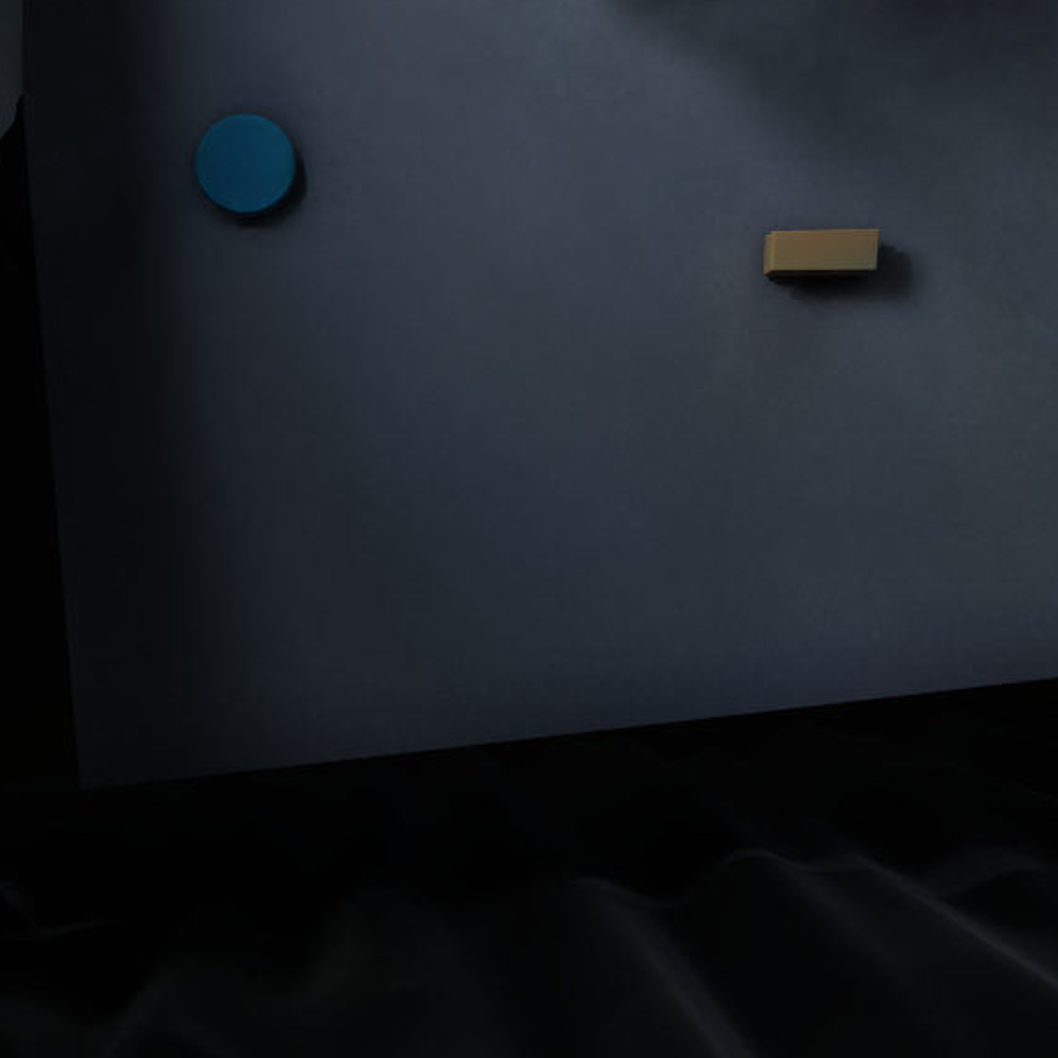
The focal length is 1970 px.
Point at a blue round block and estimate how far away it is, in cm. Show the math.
Position in the image: (248, 153)
Edges: (245, 113), (245, 216)
Span in pixels = 216 - 113 = 103 px
True span ≈ 5.6 cm
Depth = focal length * true span / span in pixels = 1970 * 5.6 / 103 = 107.1 cm
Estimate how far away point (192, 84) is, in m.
1.088
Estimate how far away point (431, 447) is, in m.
1.084
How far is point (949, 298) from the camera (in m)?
1.096
